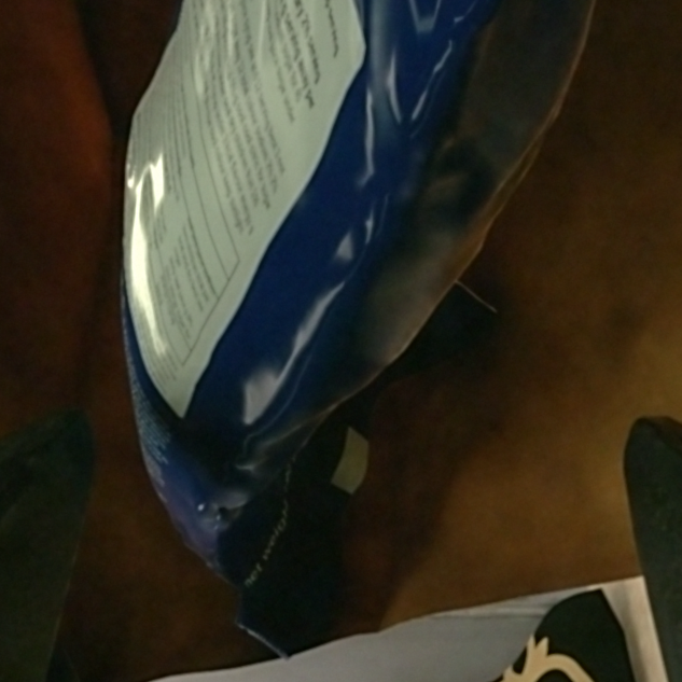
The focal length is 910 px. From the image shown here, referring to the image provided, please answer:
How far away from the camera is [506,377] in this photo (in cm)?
26.7

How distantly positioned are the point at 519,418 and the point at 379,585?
6.1 cm

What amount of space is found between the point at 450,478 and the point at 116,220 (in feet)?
0.60

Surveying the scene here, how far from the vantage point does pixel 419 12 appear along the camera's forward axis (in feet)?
0.22

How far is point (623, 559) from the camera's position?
21.2 centimetres

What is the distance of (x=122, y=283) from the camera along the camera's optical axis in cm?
16.5

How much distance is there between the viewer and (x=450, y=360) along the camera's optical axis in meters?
0.29

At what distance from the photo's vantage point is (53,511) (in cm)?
13.4

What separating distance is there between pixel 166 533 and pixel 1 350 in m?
0.08

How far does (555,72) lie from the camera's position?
0.08 metres

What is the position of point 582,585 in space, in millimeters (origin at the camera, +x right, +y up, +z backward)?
(57, -58, -210)

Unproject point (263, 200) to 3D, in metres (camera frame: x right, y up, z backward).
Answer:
(-0.009, 0.016, -0.105)

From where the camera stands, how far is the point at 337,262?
93mm

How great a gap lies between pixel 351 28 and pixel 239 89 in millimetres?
28

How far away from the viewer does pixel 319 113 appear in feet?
0.30

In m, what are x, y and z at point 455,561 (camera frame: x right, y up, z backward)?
(0.030, -0.059, -0.236)
